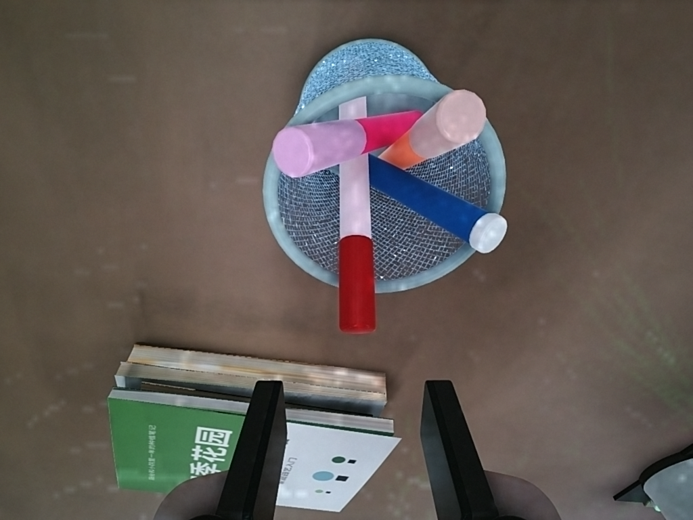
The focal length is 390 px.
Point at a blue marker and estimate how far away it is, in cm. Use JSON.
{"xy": [392, 181], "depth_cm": 17.3}
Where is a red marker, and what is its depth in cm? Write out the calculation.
Position in the image: (354, 215)
Edge pixels: (339, 196), (369, 195)
Apparent size = sqrt((369 - 339)^2 + (196 - 195)^2) = 30 px
Actual size: about 1.3 cm
Depth = focal length * actual size / apparent size = 390 * 1.3 / 30 = 16.9 cm
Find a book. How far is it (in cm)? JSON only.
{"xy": [201, 379], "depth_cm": 33.3}
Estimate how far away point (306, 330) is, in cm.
34.2
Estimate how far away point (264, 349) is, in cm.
35.8
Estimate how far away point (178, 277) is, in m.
0.303
